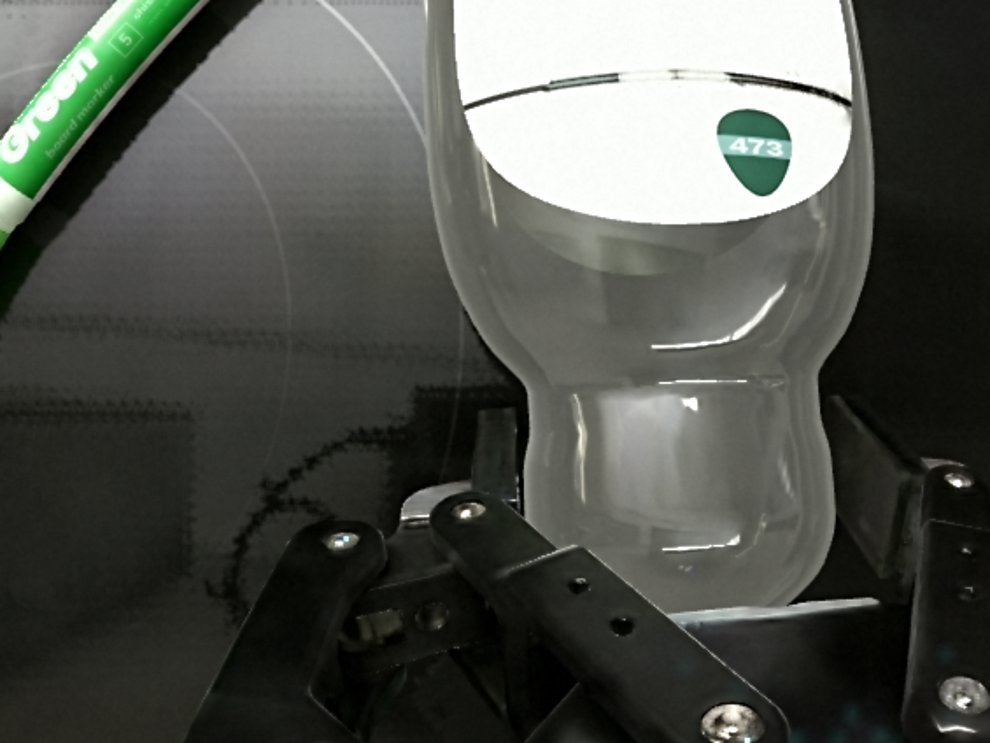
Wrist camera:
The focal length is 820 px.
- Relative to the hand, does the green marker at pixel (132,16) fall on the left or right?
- Should be left.
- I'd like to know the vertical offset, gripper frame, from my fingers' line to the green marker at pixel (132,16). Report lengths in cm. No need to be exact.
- Move 9 centimeters up.
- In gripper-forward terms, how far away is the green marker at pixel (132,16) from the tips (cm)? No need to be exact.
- The green marker at pixel (132,16) is 3 centimeters ahead.
